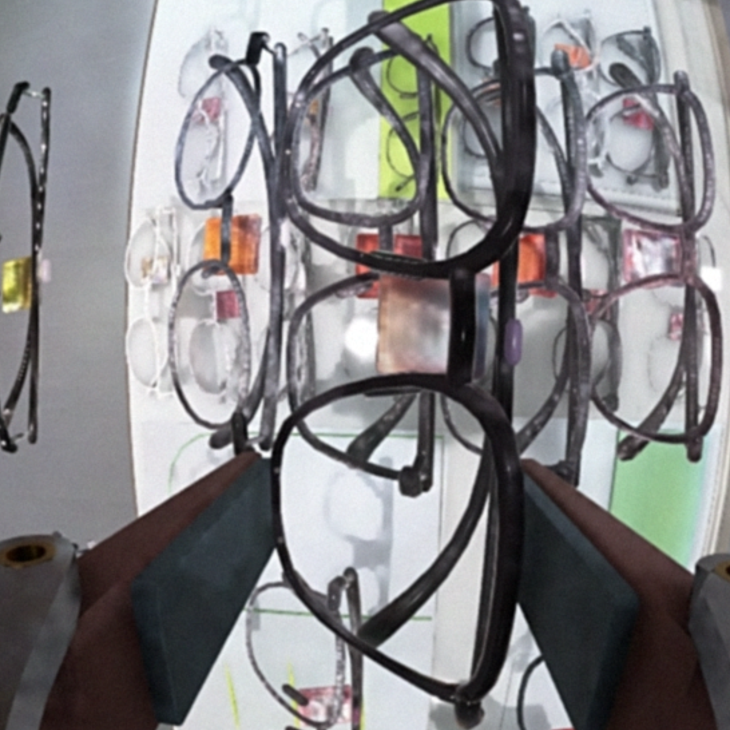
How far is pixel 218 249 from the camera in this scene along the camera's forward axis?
0.18 m

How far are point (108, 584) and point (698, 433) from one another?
174 mm

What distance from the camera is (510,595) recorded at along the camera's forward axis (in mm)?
73

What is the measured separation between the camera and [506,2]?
75 millimetres

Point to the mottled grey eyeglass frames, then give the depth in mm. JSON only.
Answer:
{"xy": [290, 673], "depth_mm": 171}

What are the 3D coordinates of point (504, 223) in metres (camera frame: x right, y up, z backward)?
(0.020, 0.021, -0.073)

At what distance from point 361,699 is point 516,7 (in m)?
0.23

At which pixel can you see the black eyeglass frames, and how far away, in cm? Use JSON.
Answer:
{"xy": [387, 559], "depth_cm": 8.5}

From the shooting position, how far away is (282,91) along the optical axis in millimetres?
169

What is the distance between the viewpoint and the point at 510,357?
0.10m

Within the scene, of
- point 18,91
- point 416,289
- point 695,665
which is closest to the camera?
point 695,665

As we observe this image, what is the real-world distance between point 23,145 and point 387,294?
0.602ft

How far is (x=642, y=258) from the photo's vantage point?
0.565ft

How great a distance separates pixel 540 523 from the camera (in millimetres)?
73

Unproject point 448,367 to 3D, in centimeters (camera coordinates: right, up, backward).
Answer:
(1.2, 0.0, -7.8)

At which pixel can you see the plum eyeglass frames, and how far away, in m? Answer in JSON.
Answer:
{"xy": [662, 320], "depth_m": 0.158}

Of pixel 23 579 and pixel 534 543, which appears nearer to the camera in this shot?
pixel 23 579

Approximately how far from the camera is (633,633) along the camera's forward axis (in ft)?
0.15

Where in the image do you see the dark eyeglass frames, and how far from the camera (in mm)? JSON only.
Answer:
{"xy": [210, 296], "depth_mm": 163}

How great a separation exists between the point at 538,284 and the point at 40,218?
7.30 inches

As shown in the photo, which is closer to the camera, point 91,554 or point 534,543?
point 91,554
